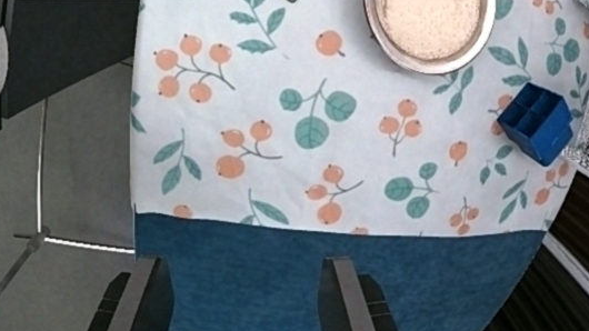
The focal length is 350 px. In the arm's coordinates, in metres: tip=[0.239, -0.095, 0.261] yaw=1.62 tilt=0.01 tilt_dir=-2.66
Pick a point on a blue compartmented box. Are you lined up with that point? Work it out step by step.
Blue compartmented box: pixel (548, 110)
Where the gripper would land: (254, 84)
Offset right in the picture ≈ 0.330 m
Offset up in the picture ≈ -0.008 m
Picture right, in the arm's axes = (cos(yaw), sin(yaw)) = (cos(1.62), sin(1.62)) = (-0.049, 0.999)
Picture up, in the arm's axes = (-sin(yaw), cos(yaw)) = (-0.999, -0.049)
Move = offset right × picture right + offset up × picture up = 0.330 × (-0.049, 0.999) + (-0.008) × (-0.999, -0.049) = (-0.008, 0.330) m
New position = tip + move = (0.239, -0.095) + (-0.008, 0.330) = (0.231, 0.235) m
Distance to move = √((-0.008)² + 0.330²) = 0.330 m
Lined up (within 0.02 m)? 0.330 ≥ 0.02, so no
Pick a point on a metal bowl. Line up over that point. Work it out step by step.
Metal bowl: pixel (469, 47)
Where the gripper would land: (254, 84)
Offset right in the picture ≈ 0.198 m
Offset up in the picture ≈ 0.049 m
Picture right, in the arm's axes = (cos(yaw), sin(yaw)) = (cos(1.62), sin(1.62)) = (-0.049, 0.999)
Picture up, in the arm's axes = (-sin(yaw), cos(yaw)) = (-0.999, -0.049)
Move = offset right × picture right + offset up × picture up = 0.198 × (-0.049, 0.999) + 0.049 × (-0.999, -0.049) = (-0.059, 0.195) m
New position = tip + move = (0.239, -0.095) + (-0.059, 0.195) = (0.180, 0.100) m
Distance to move = √((-0.059)² + 0.195²) = 0.204 m
Lined up to begin with (within 0.02 m)? 0.204 ≥ 0.02, so no
